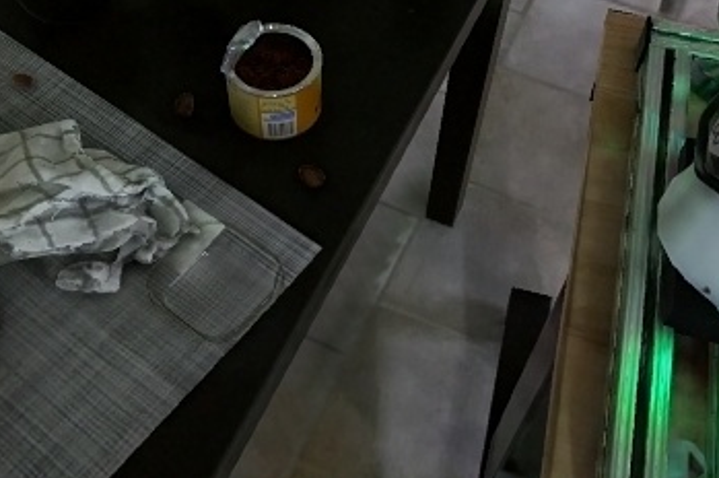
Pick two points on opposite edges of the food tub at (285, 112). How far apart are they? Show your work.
Real size ≈ 10.4 cm
Edges: (270, 23), (270, 139)
Size in pixels = 139 − 23 = 116 px
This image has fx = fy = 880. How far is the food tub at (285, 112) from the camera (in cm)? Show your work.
Distance from the camera = focal length × real size / size in pixels = 880 × 10.4 / 116 = 78.9 cm
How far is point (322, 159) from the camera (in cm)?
77.3
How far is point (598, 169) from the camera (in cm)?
79.1
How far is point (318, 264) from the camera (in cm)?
71.1
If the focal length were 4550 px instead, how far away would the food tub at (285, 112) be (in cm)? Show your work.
Distance from the camera = focal length × real size / size in pixels = 4550 × 10.4 / 116 = 407.9 cm
